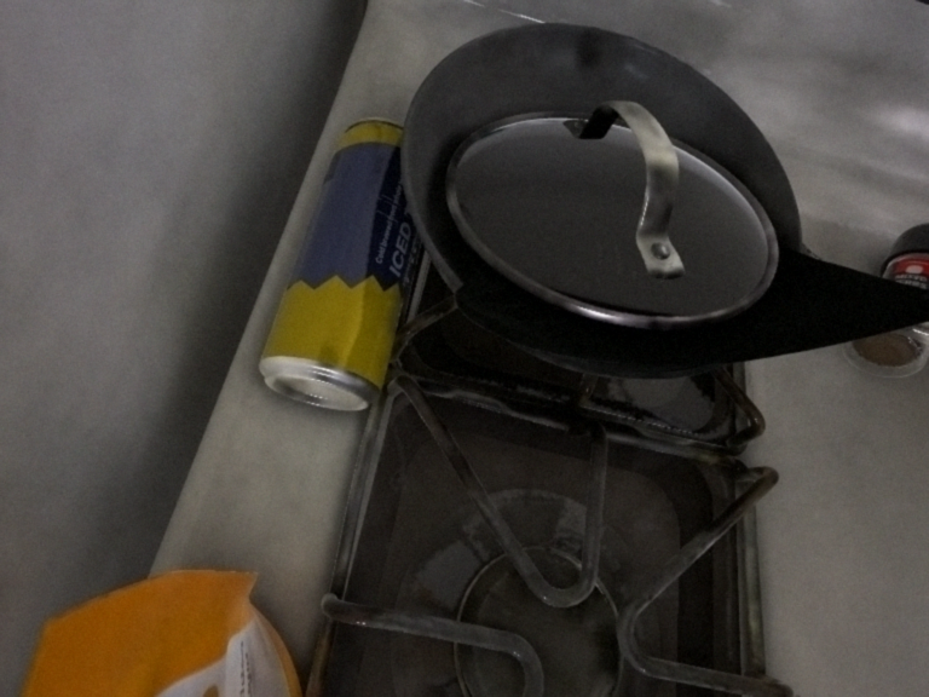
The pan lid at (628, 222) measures 9.0 centimeters across.
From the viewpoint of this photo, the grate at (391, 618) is 19.4 centimeters away.
